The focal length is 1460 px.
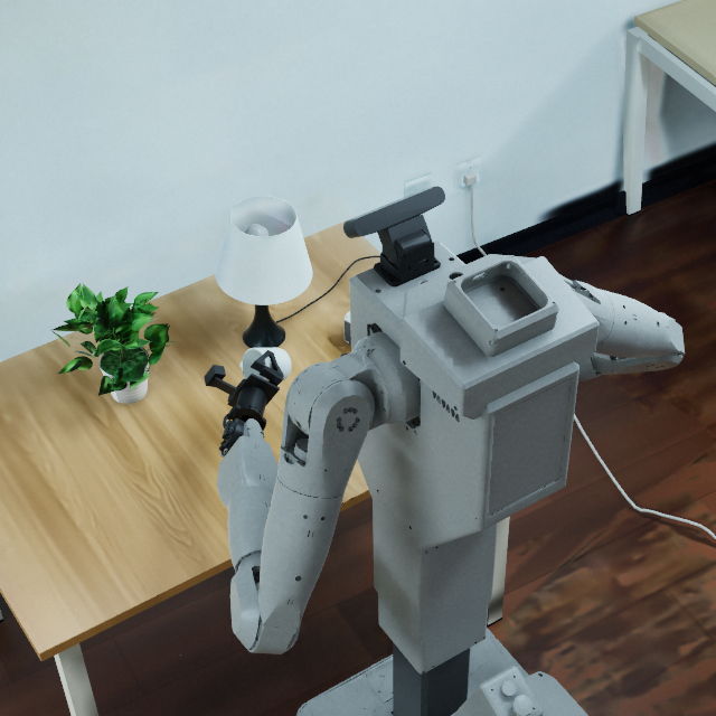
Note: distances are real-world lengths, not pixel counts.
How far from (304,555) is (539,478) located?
0.404m

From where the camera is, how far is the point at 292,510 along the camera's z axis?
2.357 m

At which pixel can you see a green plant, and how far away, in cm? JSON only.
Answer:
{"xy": [129, 378], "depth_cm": 307.0}

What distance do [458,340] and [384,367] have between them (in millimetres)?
192

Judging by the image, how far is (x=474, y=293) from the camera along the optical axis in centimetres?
222.7

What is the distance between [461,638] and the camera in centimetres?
288.2

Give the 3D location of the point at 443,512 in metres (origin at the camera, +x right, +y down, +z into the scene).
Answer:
(0.144, 0.261, 2.448)

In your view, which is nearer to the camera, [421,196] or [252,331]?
[421,196]

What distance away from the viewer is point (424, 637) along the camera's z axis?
9.181 feet

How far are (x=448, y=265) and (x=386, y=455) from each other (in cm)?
37.0

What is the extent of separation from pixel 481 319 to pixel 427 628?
864 mm

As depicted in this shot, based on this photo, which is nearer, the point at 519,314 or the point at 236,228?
the point at 519,314

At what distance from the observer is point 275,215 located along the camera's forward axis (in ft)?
10.482

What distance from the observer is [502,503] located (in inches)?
92.66

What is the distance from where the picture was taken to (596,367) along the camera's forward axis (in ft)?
9.413

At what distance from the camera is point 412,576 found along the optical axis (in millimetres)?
2682

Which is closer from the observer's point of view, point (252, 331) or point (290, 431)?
point (290, 431)

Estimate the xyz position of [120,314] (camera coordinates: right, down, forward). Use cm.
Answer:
(-49.6, -9.0, 303.5)
